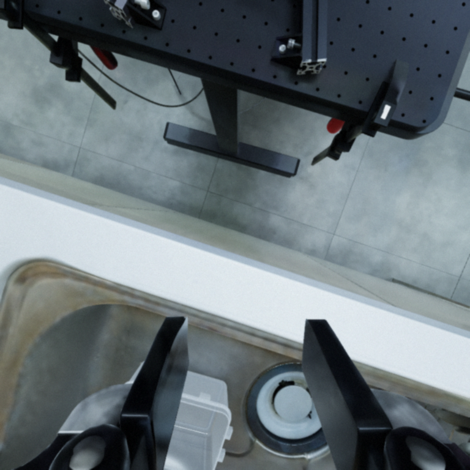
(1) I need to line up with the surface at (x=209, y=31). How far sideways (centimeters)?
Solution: left by 3.7 cm
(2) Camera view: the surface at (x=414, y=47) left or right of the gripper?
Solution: right
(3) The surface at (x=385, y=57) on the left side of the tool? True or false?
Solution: false
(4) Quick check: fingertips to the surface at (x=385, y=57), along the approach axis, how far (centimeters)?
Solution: ~29.2 cm
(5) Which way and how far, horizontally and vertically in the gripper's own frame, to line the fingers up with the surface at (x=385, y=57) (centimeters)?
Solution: right by 19.5 cm and up by 20.3 cm
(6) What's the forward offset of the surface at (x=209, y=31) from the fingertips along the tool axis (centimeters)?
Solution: ~30.2 cm
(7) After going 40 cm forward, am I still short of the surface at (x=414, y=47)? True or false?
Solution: false
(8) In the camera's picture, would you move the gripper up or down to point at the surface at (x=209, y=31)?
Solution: up
